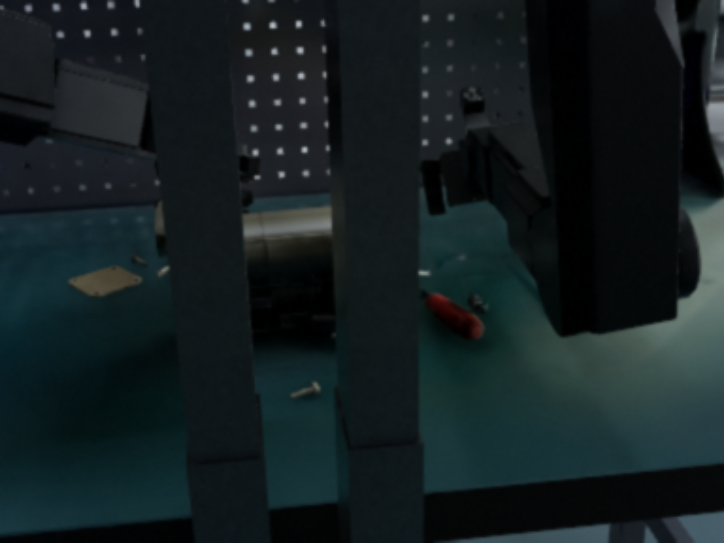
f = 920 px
I want to know how far the tan metal cover plate near (x=117, y=278) is from the camera. Measure in cm. 111.8 cm
Depth estimate for the red handled ratchet wrench near (x=438, y=308), please. Measure in cm. 97.5 cm
What distance separates the spot at pixel (x=579, y=115) from the camera? Measure in cm. 61.6 cm
Estimate the distance between the camera and the spot at pixel (x=321, y=423). Measure in cm. 81.2 cm
Looking at this photo, what's the depth of the spot at pixel (x=36, y=347)? Measure in cm. 95.8 cm
